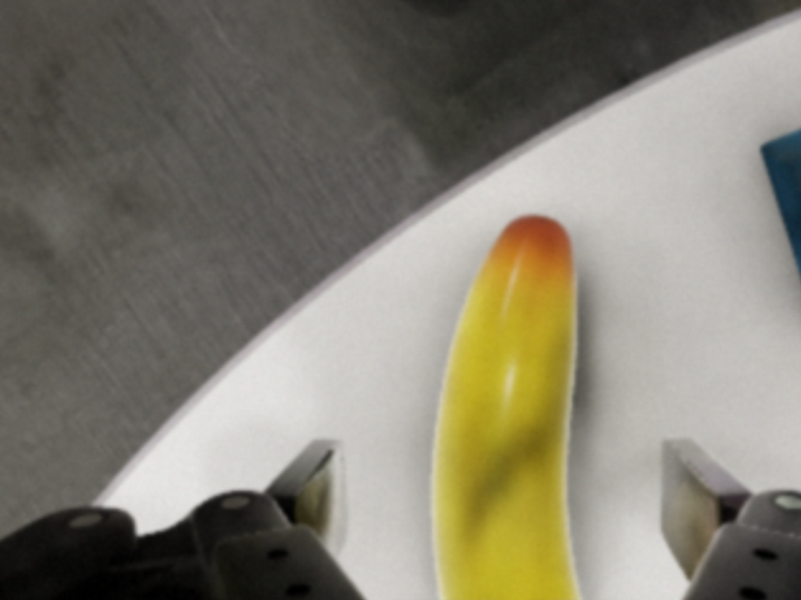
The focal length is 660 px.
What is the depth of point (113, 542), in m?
0.088
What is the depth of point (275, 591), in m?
0.063
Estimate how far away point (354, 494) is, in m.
0.192
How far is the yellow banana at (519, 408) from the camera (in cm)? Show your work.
Actual size: about 3.3 cm
Edges: (437, 410), (571, 408)
Apparent size = sqrt((571 - 437)^2 + (410 - 408)^2) = 134 px
Depth = focal length * actual size / apparent size = 660 * 3.3 / 134 = 16.3 cm
